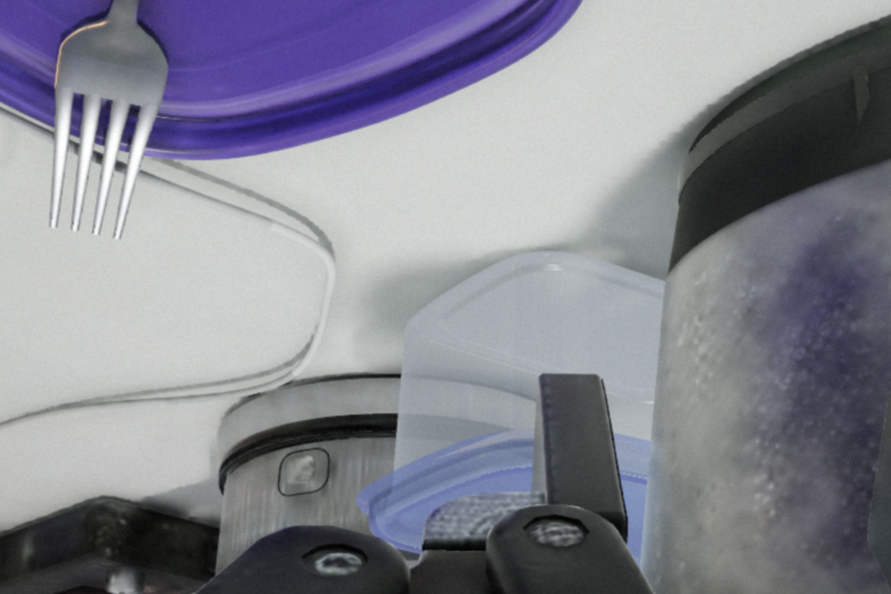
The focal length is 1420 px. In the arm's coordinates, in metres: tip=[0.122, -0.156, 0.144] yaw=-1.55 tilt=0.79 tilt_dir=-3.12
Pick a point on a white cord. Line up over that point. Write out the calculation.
White cord: pixel (217, 202)
Where the gripper would land: above the picture
Gap right in the picture ~ -0.100 m
Gap up in the picture ~ -0.206 m
Picture right, in the arm's axes = (cos(yaw), sin(yaw)) = (cos(-1.55), sin(-1.55)) = (0.021, -1.000)
Picture up, in the arm's axes = (-sin(yaw), cos(yaw)) = (1.000, 0.021)
Move = gap right * picture right + gap up * picture up = -0.100 * (0.021, -1.000) + (-0.206) * (1.000, 0.021) = (-0.208, 0.096) m
Goal = tip + move = (0.122, -0.156) + (-0.208, 0.096) = (-0.086, -0.060) m
Length of the move = sqrt((-0.208)**2 + 0.096**2) = 0.229 m
Lined up to begin with (within 0.02 m)? 0.229 >= 0.02, so no
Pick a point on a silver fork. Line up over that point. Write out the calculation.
Silver fork: pixel (117, 59)
Where the gripper would land: above the picture
Gap right in the picture ~ -0.116 m
Gap up in the picture ~ -0.142 m
Picture right, in the arm's axes = (cos(yaw), sin(yaw)) = (cos(-1.55), sin(-1.55)) = (0.021, -1.000)
Picture up, in the arm's axes = (-sin(yaw), cos(yaw)) = (1.000, 0.021)
Move = gap right * picture right + gap up * picture up = -0.116 * (0.021, -1.000) + (-0.142) * (1.000, 0.021) = (-0.144, 0.113) m
Goal = tip + move = (0.122, -0.156) + (-0.144, 0.113) = (-0.022, -0.043) m
Length of the move = sqrt((-0.144)**2 + 0.113**2) = 0.183 m
Lined up to begin with (within 0.02 m)? 0.183 >= 0.02, so no
